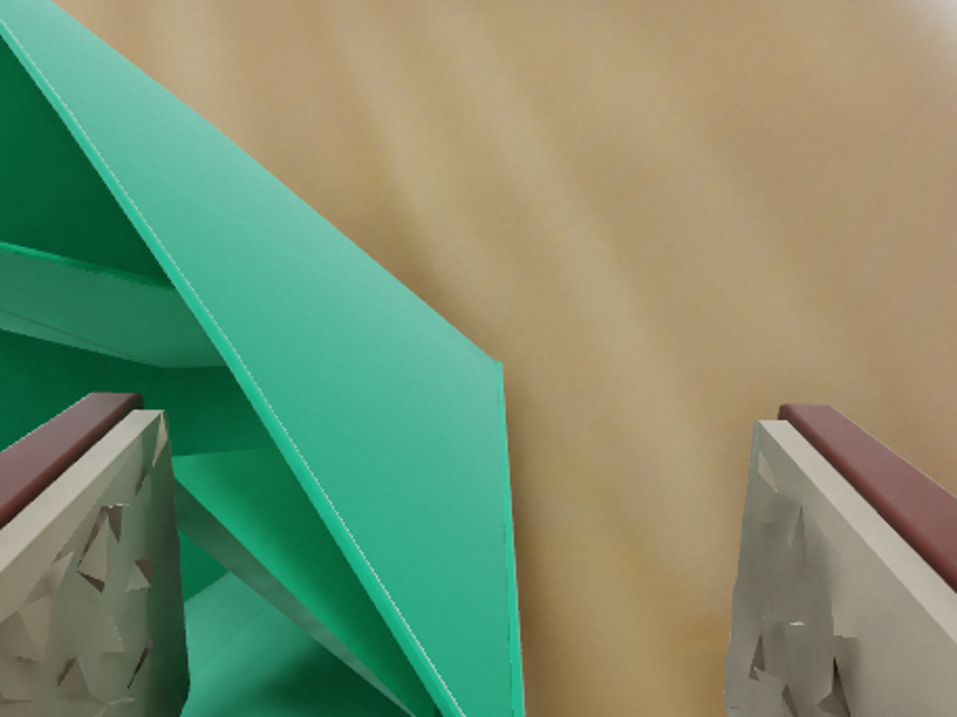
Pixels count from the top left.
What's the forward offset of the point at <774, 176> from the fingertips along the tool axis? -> That'd be 4.9 cm.
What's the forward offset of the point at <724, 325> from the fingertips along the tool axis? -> That'd be 4.1 cm.
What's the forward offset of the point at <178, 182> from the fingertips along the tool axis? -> That'd be 1.5 cm.
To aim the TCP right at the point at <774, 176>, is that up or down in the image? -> Up from the camera's view.
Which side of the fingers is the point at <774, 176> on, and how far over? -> Estimate: 3.4 cm right.
